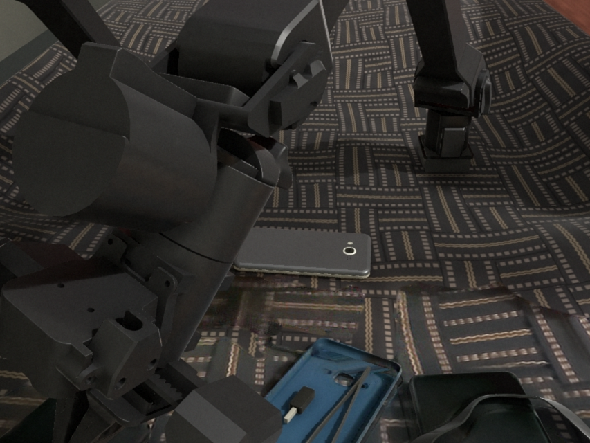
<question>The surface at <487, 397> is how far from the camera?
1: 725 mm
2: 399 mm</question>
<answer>2</answer>
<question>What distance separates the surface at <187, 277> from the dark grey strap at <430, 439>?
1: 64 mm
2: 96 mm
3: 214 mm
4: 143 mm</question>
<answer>3</answer>
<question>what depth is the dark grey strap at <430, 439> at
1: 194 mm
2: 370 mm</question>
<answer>2</answer>
